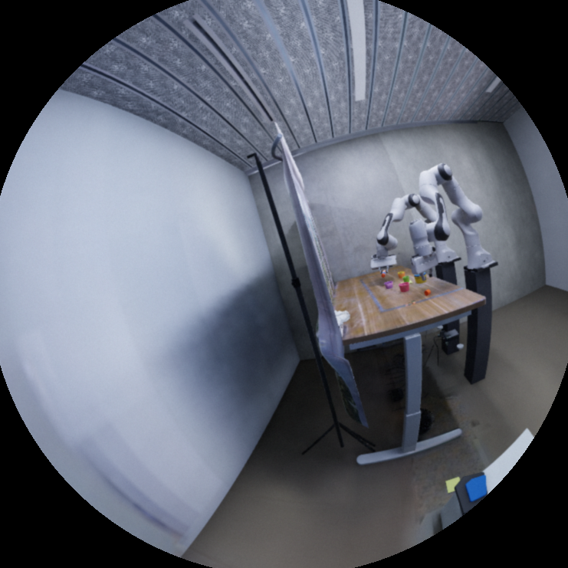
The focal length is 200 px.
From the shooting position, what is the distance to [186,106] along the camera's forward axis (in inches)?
34.88

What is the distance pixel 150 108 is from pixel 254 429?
2.333 m

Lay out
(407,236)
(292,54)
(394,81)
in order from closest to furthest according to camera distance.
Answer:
(292,54) → (394,81) → (407,236)

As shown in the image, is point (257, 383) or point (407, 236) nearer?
point (257, 383)

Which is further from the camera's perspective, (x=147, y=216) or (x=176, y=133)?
(x=176, y=133)

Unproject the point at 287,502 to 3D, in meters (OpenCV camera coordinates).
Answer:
(0.022, 1.193, 0.651)

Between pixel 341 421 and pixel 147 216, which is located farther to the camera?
pixel 341 421

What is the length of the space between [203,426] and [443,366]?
1.883 m

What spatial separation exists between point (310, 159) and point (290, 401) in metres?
2.551

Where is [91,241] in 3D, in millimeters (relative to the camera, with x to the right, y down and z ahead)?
(-789, -168, 558)

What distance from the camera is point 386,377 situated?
5.066 ft

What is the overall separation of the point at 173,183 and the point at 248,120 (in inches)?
32.47

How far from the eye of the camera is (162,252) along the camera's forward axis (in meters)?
0.945

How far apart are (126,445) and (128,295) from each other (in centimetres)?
64.9

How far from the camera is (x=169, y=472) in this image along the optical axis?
21.50 inches

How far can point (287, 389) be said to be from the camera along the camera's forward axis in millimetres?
1877

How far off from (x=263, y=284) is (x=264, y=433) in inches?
54.29

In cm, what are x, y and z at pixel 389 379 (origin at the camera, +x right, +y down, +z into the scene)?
(92.5, 84.9, 150.0)

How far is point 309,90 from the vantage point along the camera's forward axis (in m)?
1.029

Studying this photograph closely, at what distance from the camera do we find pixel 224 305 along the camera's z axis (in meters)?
1.367

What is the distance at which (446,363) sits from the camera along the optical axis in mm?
1313

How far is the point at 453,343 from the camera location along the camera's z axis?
1.374 m

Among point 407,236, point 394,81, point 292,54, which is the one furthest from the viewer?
point 407,236
